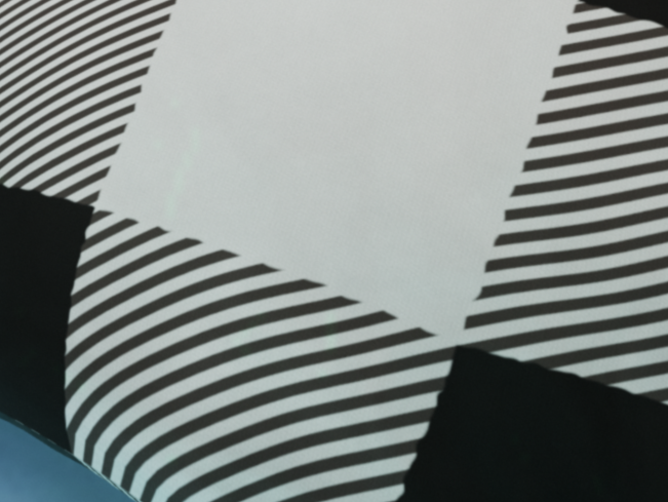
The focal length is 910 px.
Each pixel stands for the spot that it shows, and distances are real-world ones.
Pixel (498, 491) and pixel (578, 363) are 26 mm apart.
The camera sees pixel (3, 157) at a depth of 192 mm.
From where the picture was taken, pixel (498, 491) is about 157 mm away.
